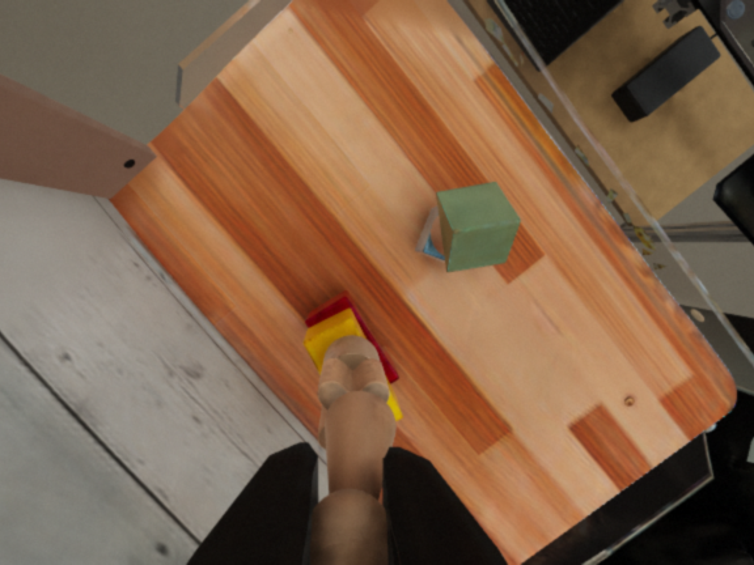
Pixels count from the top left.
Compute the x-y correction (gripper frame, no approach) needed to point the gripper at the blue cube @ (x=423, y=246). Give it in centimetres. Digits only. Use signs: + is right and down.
[4.4, -6.1]

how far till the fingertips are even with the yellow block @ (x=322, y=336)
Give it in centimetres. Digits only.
9.2

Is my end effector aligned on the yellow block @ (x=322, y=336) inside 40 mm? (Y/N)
Y

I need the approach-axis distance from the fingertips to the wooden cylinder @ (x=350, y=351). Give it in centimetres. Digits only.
6.6

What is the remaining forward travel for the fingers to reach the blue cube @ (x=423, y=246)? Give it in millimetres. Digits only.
125

